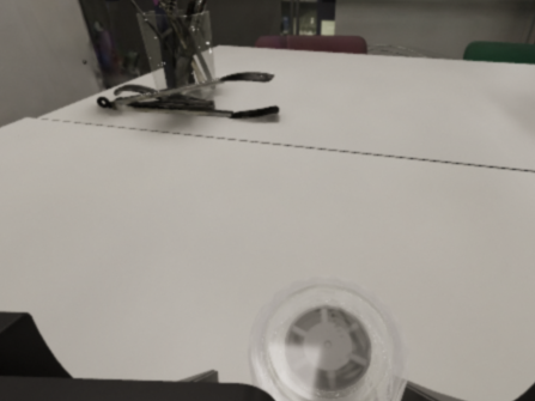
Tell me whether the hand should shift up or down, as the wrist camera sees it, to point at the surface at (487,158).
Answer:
up
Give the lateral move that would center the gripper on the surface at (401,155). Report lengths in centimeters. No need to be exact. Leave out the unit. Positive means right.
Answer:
+14
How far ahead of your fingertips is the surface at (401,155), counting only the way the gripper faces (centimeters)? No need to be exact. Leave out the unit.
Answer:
36
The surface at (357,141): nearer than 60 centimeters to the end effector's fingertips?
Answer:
Yes
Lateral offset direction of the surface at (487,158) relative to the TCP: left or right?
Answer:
right
